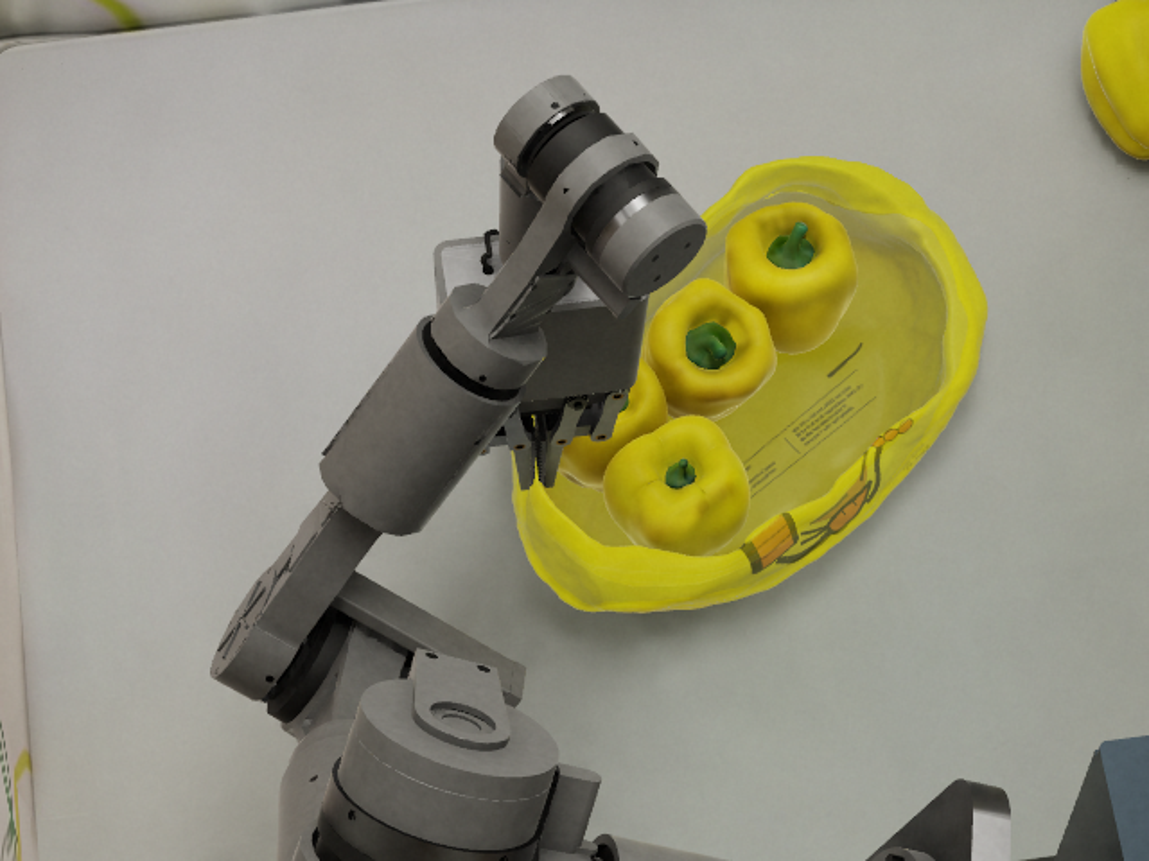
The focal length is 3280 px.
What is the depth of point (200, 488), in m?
1.813
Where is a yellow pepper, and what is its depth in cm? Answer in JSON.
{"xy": [785, 278], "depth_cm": 177.5}
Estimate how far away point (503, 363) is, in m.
1.418
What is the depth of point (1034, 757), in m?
1.738
